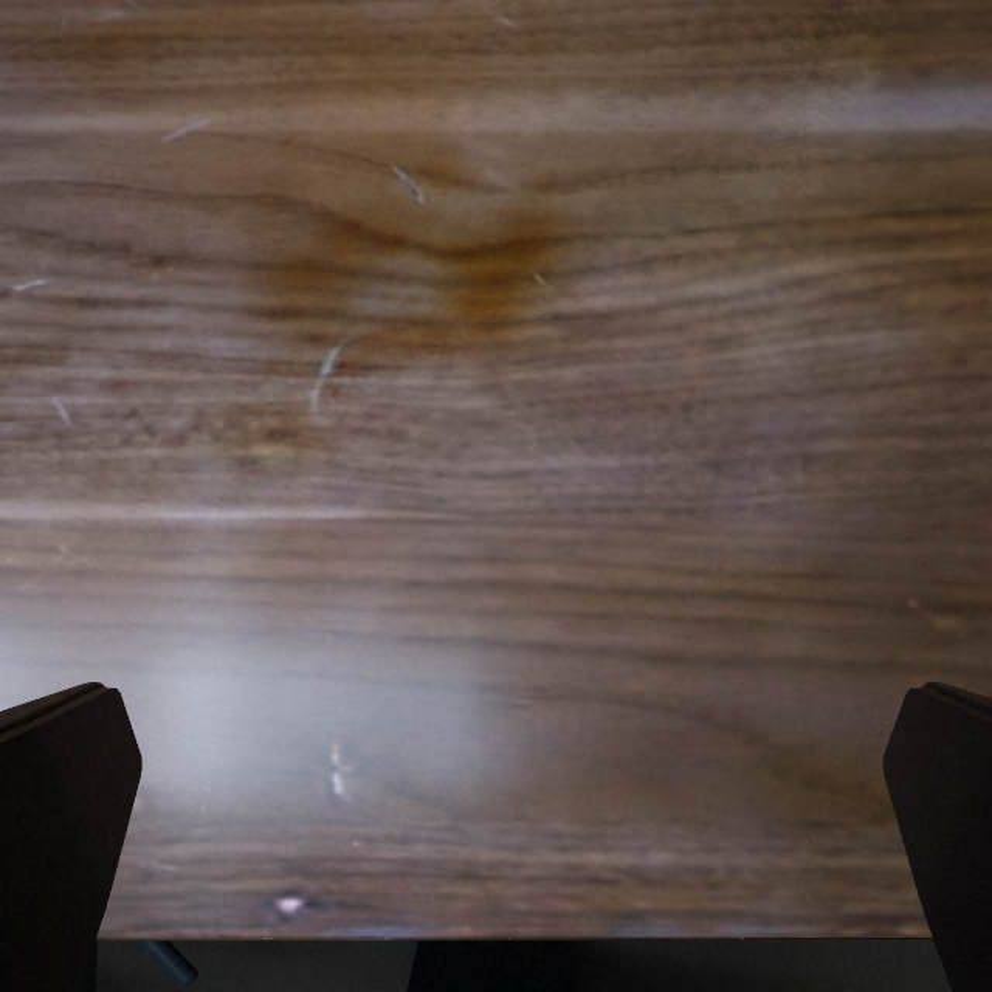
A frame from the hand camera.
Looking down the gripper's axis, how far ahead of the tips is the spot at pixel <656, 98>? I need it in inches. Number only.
9.9
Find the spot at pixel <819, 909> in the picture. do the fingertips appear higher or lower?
higher
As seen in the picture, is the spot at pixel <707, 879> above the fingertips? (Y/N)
N
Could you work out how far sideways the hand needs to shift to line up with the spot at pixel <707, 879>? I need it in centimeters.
right by 5.3
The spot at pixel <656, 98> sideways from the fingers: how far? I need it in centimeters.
right by 4.3
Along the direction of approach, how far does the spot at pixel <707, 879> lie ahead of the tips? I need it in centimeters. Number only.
9.7
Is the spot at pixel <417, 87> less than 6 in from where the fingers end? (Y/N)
N
